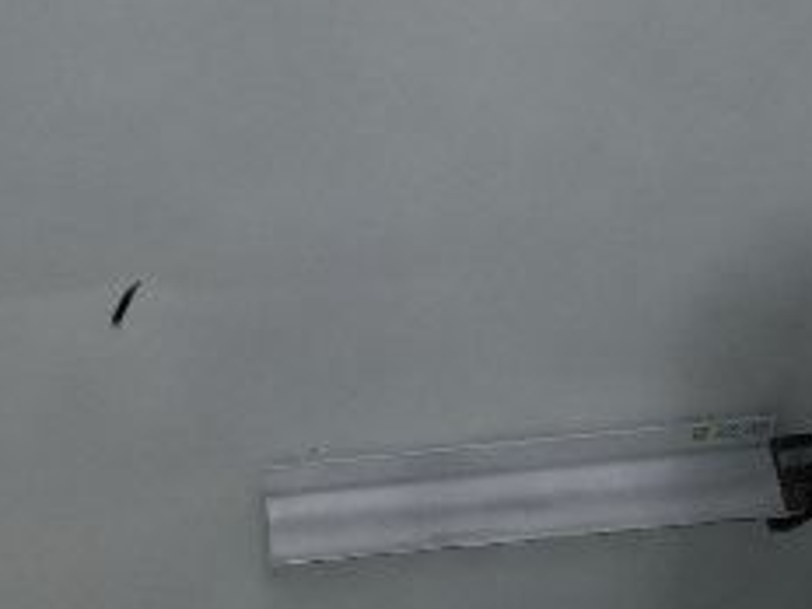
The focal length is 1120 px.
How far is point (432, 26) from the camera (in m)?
0.52
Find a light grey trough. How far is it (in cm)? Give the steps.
Pixel: (376, 519)
Endpoints: (527, 441), (537, 538)
Span in pixels = √((537 - 527)² + (538 - 441)²) = 98 px
True span ≈ 5.9 cm
Depth = focal length × true span / span in pixels = 1120 × 5.9 / 98 = 67.4 cm
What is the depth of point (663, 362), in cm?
64.3
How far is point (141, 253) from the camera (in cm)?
58.8
